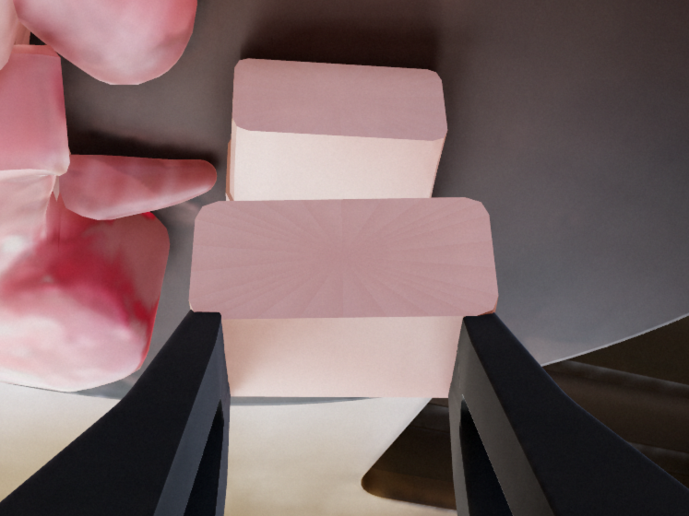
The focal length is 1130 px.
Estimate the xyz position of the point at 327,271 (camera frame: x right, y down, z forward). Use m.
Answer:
(-0.002, 0.002, 0.145)

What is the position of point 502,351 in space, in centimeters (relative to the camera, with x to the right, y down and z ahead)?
(1.8, 1.1, 13.1)

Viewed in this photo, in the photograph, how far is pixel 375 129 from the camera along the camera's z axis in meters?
0.204

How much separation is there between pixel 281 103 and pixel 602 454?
11.4cm

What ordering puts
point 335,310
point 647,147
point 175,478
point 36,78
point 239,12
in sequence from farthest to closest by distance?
point 647,147 > point 239,12 > point 36,78 > point 335,310 > point 175,478

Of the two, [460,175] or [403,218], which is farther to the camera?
[460,175]

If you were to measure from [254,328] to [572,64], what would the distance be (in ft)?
0.335

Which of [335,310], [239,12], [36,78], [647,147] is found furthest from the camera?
[647,147]

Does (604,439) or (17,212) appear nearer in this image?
(604,439)

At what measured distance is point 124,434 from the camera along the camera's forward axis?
110 millimetres

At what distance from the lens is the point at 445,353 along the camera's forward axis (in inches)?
5.83

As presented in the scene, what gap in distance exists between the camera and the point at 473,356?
0.436 feet

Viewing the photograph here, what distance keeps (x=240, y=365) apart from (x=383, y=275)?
0.90 inches

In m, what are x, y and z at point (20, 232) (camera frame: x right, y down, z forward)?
(-0.062, -0.005, 0.215)

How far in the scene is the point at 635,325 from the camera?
0.940ft

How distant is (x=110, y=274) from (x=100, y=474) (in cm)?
13.7

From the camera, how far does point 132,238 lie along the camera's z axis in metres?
0.242

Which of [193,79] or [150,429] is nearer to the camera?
[150,429]

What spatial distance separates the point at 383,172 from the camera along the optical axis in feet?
0.690

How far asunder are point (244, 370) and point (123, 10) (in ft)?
0.214

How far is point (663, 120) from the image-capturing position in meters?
0.229

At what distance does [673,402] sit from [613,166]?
299mm

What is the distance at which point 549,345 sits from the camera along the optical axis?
0.293 m
